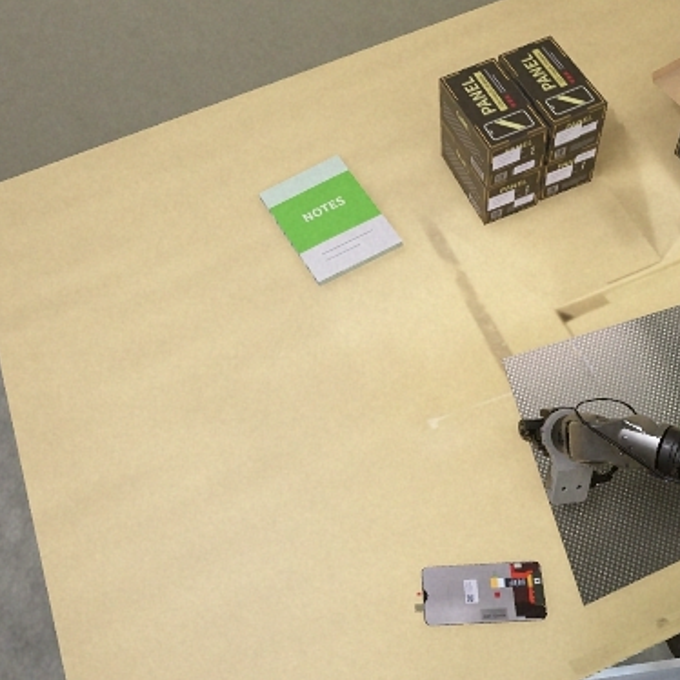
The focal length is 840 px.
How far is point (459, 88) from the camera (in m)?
1.266
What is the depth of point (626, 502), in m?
1.095
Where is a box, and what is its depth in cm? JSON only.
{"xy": [499, 110], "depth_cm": 123.6}
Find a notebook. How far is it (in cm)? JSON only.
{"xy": [330, 191], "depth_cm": 139.4}
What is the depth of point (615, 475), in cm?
111.5
